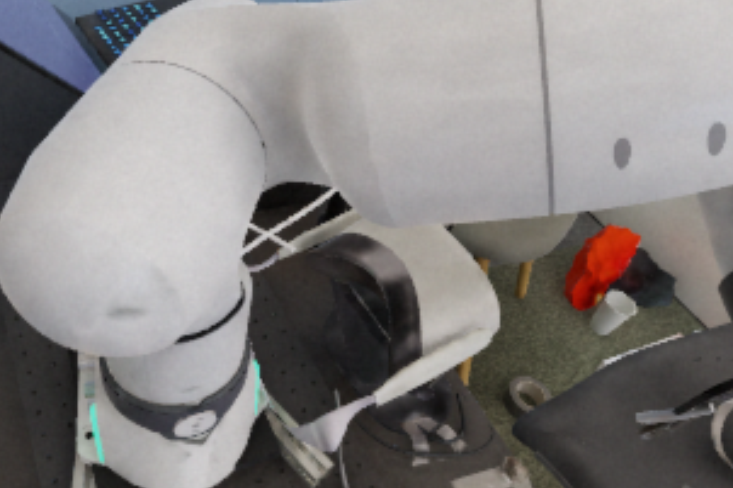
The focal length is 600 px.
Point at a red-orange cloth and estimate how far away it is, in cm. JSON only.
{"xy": [622, 246], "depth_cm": 176.3}
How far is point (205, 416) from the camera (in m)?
0.464
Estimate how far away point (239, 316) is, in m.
0.408
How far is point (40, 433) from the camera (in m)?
0.597
